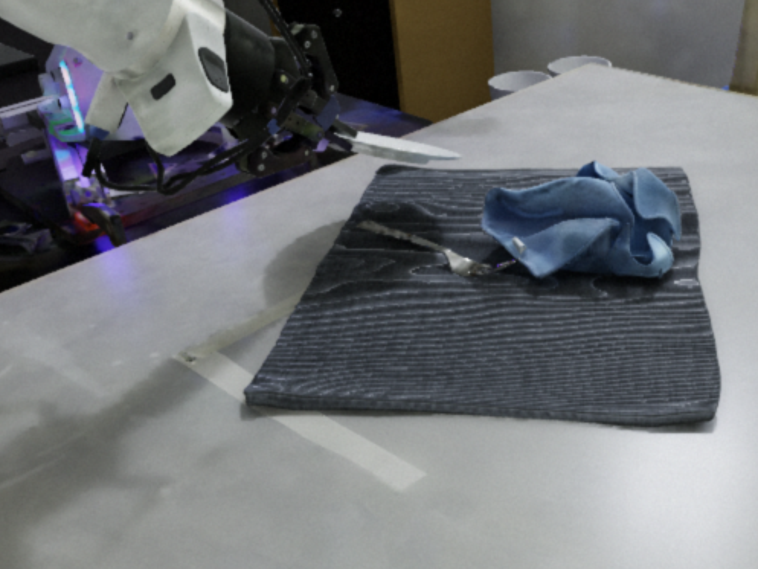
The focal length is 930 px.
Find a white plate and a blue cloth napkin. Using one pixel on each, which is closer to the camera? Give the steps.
White plate: pixel (429, 151), depth ≈ 89.3 cm
Blue cloth napkin: pixel (566, 228), depth ≈ 76.5 cm
Depths: 76.5 < 89.3
Closer to the camera: blue cloth napkin
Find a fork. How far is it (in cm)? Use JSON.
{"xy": [472, 272], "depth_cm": 78.5}
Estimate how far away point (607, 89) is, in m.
1.184
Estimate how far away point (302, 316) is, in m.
0.752
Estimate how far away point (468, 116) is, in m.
1.135
